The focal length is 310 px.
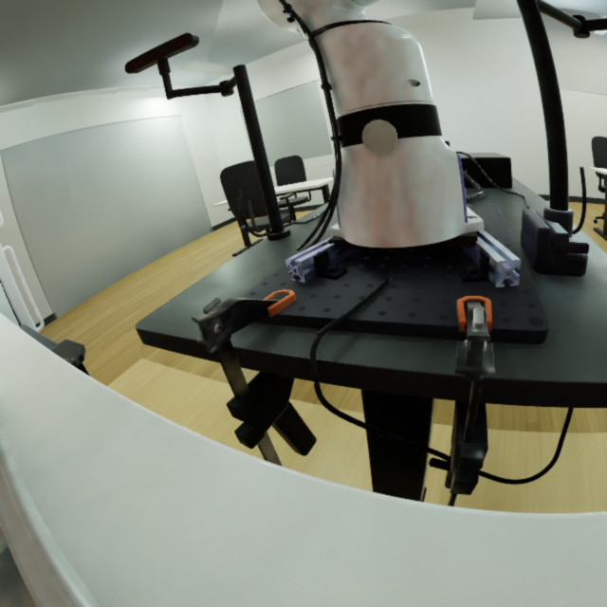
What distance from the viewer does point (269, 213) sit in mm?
578

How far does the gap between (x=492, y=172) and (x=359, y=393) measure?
1.040 m

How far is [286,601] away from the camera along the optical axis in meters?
0.076

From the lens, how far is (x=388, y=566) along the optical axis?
0.082m

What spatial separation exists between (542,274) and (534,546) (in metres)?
0.295

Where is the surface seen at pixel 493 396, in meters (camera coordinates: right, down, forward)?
(0.130, 0.064, 0.179)

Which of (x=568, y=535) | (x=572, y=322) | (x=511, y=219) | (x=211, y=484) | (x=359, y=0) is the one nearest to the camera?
(x=568, y=535)

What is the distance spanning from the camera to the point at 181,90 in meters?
0.494

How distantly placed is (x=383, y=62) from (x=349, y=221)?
17.4 cm

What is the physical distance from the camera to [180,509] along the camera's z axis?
0.119 meters

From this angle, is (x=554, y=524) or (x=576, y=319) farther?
(x=576, y=319)

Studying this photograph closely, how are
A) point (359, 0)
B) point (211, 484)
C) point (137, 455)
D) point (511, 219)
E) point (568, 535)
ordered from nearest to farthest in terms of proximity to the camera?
point (568, 535)
point (211, 484)
point (137, 455)
point (359, 0)
point (511, 219)

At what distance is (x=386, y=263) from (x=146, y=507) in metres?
0.322

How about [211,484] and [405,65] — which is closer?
[211,484]

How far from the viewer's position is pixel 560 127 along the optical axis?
218 mm

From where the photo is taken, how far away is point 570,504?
1.901 feet

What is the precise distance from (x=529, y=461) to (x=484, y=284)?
0.996 m

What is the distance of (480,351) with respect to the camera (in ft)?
0.458

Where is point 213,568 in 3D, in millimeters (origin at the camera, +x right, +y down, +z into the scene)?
(-36, 107, 90)

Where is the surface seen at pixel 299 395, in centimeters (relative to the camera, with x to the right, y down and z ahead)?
(-2.0, 43.4, 141.7)

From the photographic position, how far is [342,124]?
0.280 meters

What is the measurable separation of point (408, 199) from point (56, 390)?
394 mm

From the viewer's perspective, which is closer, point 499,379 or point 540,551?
point 540,551
